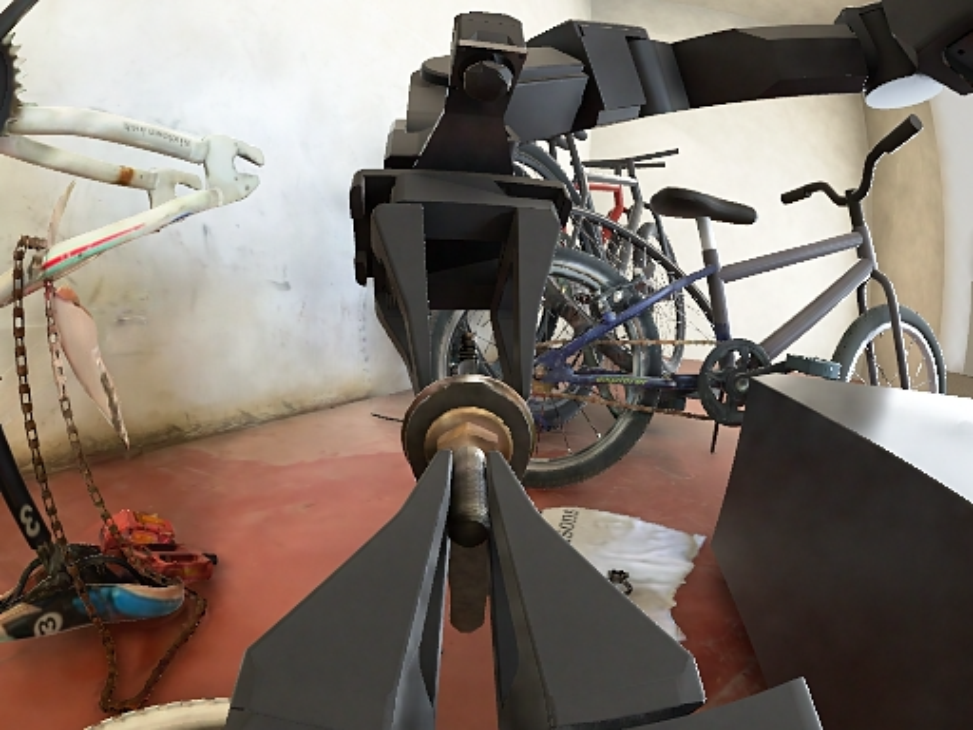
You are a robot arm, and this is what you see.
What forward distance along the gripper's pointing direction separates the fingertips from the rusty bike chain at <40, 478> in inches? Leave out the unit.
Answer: 1.5
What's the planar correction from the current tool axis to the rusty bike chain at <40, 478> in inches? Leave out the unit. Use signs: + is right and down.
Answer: (-12.5, 3.3)
